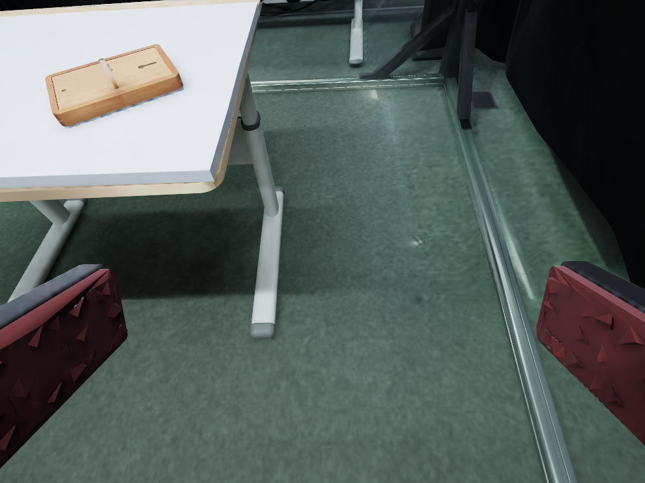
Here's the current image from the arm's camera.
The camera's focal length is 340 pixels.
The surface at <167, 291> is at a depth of ninety-eight centimetres.
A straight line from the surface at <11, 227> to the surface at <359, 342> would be one hundred twenty-four centimetres long.
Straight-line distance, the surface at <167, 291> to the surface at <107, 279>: one hundred one centimetres.
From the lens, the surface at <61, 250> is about one hundred eight centimetres away.
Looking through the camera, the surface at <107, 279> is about seven centimetres away.
